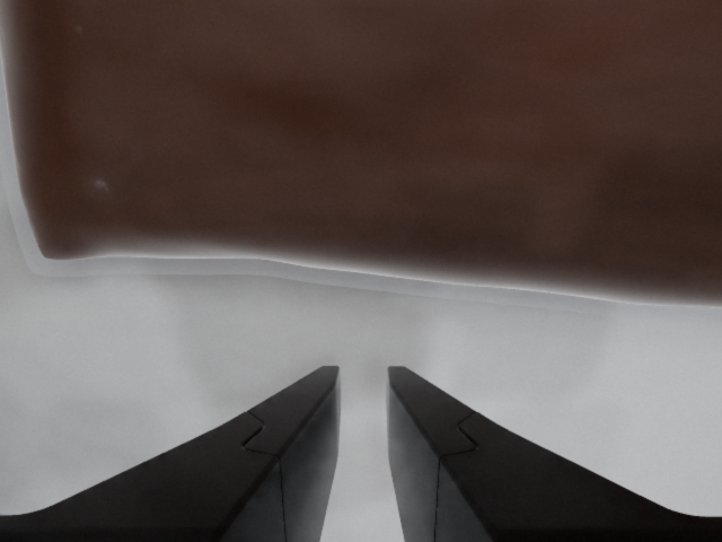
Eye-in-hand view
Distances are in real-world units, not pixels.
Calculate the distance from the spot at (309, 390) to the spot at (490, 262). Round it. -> It comes to 5 centimeters.
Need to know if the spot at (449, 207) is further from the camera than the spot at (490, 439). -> yep
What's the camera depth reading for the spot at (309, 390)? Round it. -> I'd estimate 10 centimeters.
